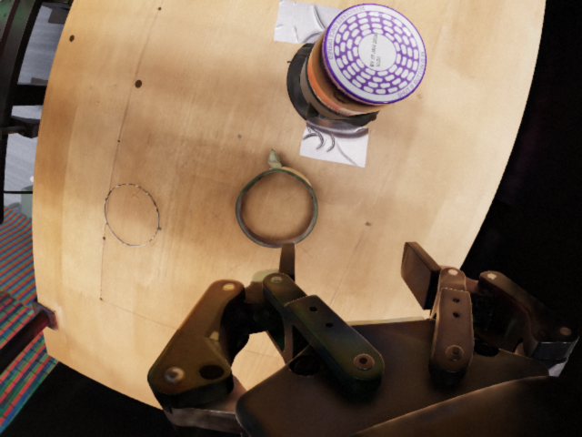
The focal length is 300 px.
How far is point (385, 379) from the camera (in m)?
0.068
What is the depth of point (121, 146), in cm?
29.9
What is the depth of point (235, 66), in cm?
27.6
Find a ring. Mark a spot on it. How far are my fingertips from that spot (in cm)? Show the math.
Where the fingertips would meet: at (347, 255), depth ≈ 16.7 cm
Ring: at (274, 164), depth ≈ 29.8 cm
Ahead = object depth - fingertip depth = 29.8 - 16.7 = 13.1 cm
Right of the fingertips ≈ -4.9 cm
Down from the fingertips ≈ -7.6 cm
Total distance = sqrt(ahead^2 + right^2 + down^2) = sqrt(13.1^2 + (-4.9)^2 + (-7.6)^2) = 15.9 cm
